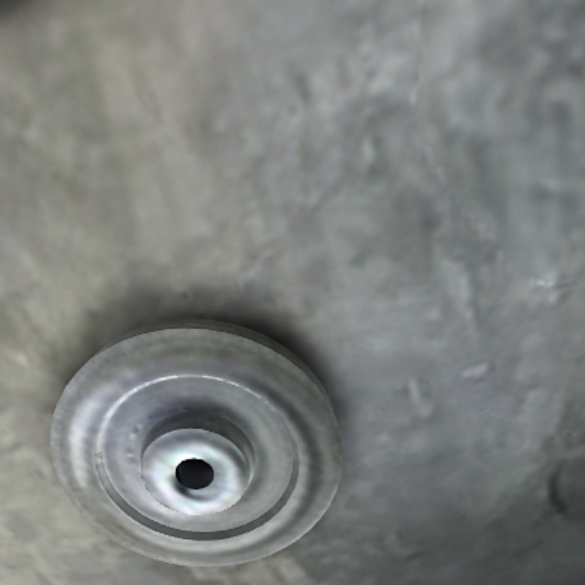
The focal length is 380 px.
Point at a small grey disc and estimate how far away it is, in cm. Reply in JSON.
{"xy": [264, 396], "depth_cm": 11.6}
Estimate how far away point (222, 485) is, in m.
0.123
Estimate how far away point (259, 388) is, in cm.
11.6
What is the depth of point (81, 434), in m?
0.122
